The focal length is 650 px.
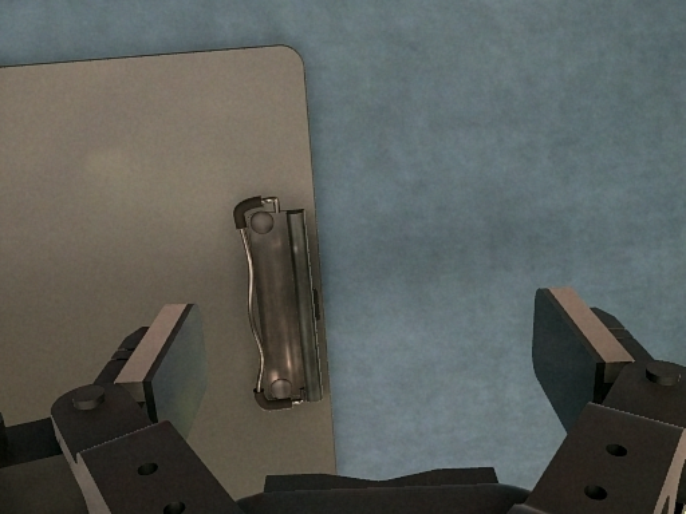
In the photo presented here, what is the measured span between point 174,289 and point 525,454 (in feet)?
0.606

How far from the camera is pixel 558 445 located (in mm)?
317

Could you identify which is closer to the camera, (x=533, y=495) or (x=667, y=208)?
(x=533, y=495)

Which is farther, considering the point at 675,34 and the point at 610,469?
the point at 675,34

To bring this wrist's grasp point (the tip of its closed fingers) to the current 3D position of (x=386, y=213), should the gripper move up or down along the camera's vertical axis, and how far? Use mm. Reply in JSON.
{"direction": "up", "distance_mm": 36}

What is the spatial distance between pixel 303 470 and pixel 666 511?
0.246 metres

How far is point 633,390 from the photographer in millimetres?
101

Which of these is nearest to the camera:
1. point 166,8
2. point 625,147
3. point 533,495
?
point 533,495

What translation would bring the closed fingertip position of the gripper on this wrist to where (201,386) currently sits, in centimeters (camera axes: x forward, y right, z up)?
(-0.6, -3.8, -1.3)

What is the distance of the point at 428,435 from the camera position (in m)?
0.313

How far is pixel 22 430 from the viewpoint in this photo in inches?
4.25

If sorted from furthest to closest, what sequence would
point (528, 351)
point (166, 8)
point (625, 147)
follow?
1. point (528, 351)
2. point (625, 147)
3. point (166, 8)

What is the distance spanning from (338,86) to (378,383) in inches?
5.34

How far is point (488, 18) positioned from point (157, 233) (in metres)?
0.164

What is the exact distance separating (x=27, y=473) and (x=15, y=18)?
0.717 feet

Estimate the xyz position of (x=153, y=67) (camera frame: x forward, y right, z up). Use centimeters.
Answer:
(26.2, -7.6, 7.6)

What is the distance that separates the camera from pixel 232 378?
29.7 cm

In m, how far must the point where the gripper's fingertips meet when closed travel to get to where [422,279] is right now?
0.142

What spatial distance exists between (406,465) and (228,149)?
0.563 ft

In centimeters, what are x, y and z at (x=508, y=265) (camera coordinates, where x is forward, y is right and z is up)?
(29.2, 7.4, -0.4)

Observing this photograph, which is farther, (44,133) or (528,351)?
(528,351)

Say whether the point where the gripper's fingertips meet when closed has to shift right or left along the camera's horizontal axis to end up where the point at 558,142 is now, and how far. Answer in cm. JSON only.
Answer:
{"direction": "right", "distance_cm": 8.6}

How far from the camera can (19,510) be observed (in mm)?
102

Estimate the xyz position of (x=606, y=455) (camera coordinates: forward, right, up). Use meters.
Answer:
(0.079, 0.032, -0.024)

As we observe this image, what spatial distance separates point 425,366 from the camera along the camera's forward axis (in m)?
0.303

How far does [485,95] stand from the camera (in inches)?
10.75

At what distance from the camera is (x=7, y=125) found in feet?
0.870
